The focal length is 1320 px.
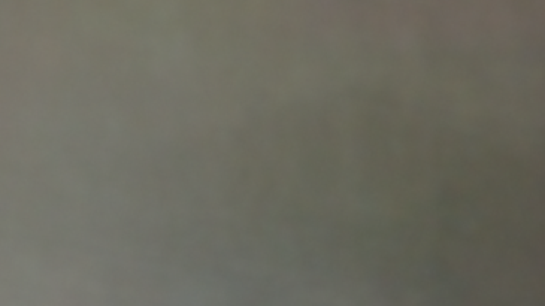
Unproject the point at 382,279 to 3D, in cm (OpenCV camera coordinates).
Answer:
(1.1, 1.2, 12.9)

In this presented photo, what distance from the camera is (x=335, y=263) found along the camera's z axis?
0.415 ft

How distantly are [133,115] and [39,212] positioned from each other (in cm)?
1.2

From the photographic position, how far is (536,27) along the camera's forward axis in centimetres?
11.8

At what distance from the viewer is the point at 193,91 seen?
0.11 metres

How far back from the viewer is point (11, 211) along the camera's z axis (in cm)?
11.7

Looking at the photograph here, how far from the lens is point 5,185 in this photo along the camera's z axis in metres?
0.12

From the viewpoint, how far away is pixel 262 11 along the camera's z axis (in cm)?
11.2

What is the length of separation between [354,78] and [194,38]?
15 millimetres

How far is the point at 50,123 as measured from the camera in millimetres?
113

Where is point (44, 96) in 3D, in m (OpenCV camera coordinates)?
(-0.019, -0.005, 0.112)

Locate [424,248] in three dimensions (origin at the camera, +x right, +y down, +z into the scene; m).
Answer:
(0.015, 0.009, 0.128)

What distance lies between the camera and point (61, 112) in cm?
11.3

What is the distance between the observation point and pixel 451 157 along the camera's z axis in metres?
0.12
